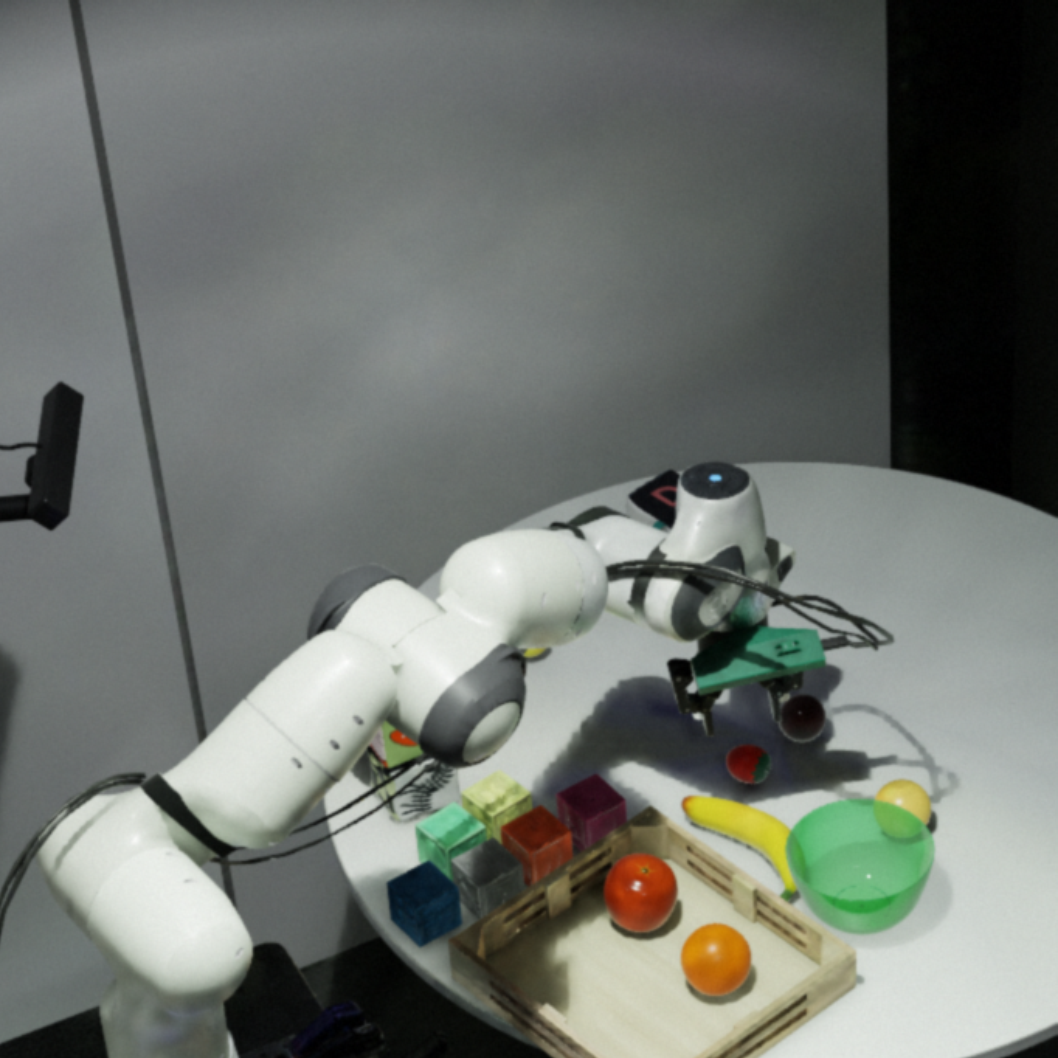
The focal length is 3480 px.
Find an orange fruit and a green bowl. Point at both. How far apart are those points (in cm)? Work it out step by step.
Orange fruit: pixel (725, 965), depth ≈ 342.9 cm
Green bowl: pixel (889, 858), depth ≈ 357.4 cm
Offset across the image ≈ 20.3 cm
Depth offset = 357.4 − 342.9 = 14.5 cm
Straight-line distance = √(offset across the image² + depth offset²) = √(20.3² + 14.5²) = 24.9 cm
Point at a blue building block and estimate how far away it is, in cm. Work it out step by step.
Pixel: (424, 912)
Edges: (408, 871), (441, 935)
Size in the image = √((441 − 408)² + (935 − 871)²) = 72 px
Actual size ≈ 7.4 cm
Depth = focal length × actual size ÷ size in the image = 3480 × 7.4 ÷ 72 = 357.7 cm
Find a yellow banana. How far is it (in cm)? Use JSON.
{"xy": [756, 832], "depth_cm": 360.5}
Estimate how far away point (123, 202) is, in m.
3.767
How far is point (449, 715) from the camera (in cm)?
305.7
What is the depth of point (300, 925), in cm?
451.4
